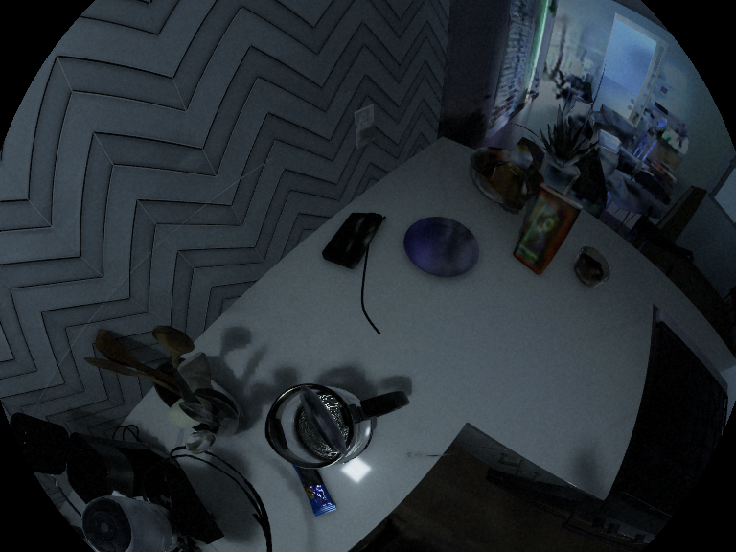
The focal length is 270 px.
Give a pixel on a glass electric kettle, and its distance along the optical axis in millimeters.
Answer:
(303,433), 458 millimeters

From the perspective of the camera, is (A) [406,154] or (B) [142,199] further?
(A) [406,154]

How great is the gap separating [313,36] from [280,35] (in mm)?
82

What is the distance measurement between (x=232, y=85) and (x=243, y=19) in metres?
0.128

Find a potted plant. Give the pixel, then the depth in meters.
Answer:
(563,176), 0.684 meters

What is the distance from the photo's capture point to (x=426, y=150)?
101.2 cm

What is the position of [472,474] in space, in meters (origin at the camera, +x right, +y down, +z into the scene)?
(0.563, 1.067, 1.081)

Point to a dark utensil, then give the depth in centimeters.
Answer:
[205,393], 24.4 centimeters

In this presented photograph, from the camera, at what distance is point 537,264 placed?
2.171 ft

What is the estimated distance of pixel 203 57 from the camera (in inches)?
10.63

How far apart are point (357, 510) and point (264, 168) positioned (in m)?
0.752

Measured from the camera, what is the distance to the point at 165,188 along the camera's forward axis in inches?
14.20

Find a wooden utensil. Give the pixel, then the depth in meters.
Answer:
(120, 353), 0.368 meters

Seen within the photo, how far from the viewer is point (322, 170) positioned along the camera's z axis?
664 mm

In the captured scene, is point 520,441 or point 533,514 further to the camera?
point 533,514

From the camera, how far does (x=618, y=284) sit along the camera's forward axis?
638 mm

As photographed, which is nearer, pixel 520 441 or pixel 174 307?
pixel 520 441

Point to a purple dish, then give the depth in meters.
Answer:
[457, 253], 0.721 meters

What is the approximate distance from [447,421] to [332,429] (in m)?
0.362

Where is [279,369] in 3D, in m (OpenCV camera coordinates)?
(-0.206, 0.217, 0.573)

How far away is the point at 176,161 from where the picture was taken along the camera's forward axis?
35.2cm

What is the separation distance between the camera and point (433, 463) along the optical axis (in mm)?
449
